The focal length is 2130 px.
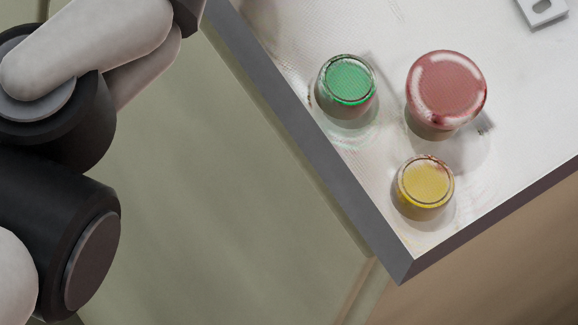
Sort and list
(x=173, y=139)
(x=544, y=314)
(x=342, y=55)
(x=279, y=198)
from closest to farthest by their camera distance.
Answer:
(x=342, y=55)
(x=279, y=198)
(x=173, y=139)
(x=544, y=314)

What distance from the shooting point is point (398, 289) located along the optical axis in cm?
119.3

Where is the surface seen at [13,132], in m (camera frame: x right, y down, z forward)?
(-0.117, -0.013, 0.906)

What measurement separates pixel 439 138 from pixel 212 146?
25.2 centimetres

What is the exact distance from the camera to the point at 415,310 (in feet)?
4.207

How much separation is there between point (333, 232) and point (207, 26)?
0.444ft

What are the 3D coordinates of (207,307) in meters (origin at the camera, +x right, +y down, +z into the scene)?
(-0.055, 0.097, 1.434)

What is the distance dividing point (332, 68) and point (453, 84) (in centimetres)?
6.1

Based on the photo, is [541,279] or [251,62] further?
[541,279]

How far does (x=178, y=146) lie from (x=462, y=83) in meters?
0.336

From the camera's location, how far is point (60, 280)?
35.02 inches

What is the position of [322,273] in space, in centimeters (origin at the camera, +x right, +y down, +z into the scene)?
(1.9, 6.3, 121.3)

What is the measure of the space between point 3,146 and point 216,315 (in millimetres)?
533

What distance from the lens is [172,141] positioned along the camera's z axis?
1322mm

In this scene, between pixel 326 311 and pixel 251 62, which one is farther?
pixel 326 311

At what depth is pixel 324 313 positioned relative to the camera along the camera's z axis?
1.244 meters

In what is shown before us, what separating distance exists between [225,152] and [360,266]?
5.27 inches

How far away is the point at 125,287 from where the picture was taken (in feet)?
5.198

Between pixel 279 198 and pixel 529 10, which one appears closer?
pixel 529 10

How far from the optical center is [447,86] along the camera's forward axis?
3.335 feet

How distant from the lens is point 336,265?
1.188 m

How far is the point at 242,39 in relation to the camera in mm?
1069

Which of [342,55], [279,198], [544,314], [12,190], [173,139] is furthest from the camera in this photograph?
[544,314]
